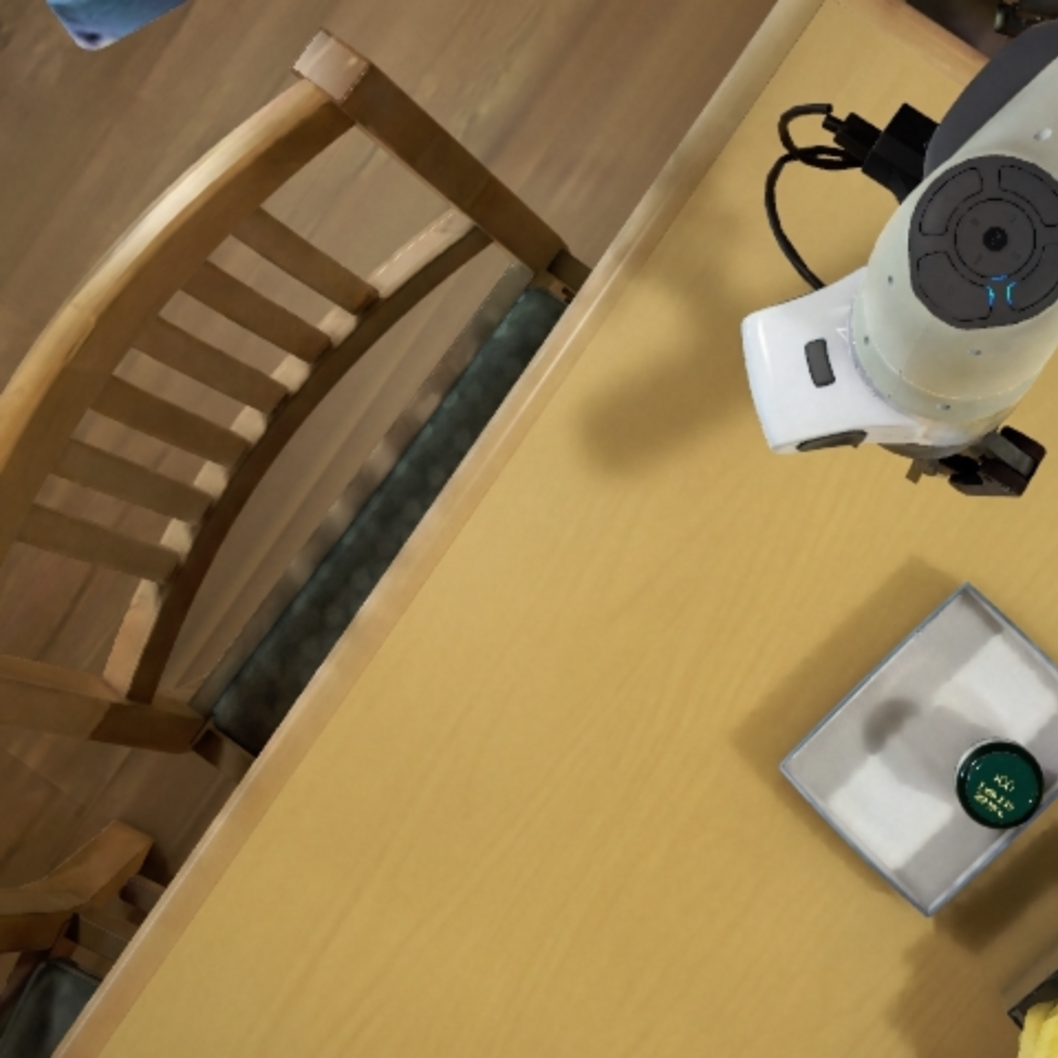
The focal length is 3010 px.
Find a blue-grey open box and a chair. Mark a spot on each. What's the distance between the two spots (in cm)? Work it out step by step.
Blue-grey open box: pixel (929, 693), depth: about 180.9 cm
Chair: pixel (166, 254), depth: about 176.2 cm
Difference across the image: about 51.9 cm
Depth difference = 180.9 - 176.2 = 4.7 cm
Distance = sqrt(difference across the image^2 + depth difference^2) = sqrt(51.9^2 + 4.7^2) = 52.1 cm
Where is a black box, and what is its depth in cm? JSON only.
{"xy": [1041, 979], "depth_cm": 170.4}
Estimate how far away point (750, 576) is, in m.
1.822
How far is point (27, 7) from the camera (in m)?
2.658
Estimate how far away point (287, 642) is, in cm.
216.7
